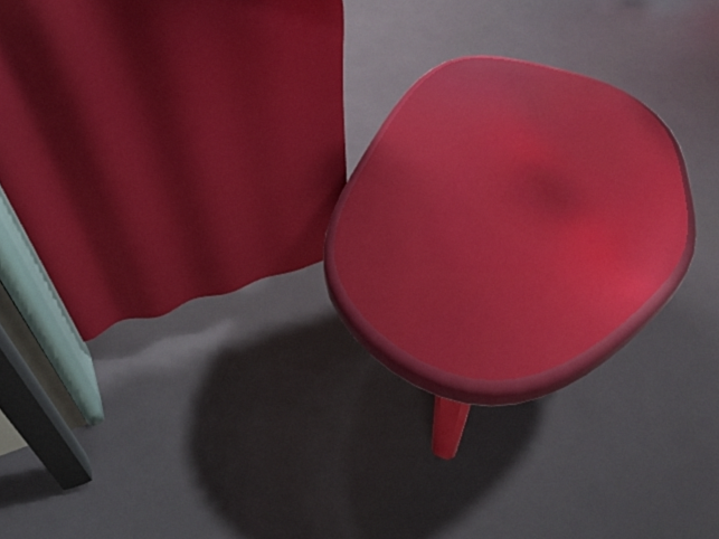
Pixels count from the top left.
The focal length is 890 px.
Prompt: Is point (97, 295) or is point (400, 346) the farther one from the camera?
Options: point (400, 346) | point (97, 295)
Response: point (97, 295)

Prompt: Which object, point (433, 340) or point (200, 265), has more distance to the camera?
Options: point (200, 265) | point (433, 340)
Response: point (200, 265)

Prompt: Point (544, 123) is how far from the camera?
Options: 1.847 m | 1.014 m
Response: 1.014 m

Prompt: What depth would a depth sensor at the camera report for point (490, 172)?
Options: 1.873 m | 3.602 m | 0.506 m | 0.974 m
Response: 0.974 m

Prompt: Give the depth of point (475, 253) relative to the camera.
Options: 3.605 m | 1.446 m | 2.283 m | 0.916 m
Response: 0.916 m

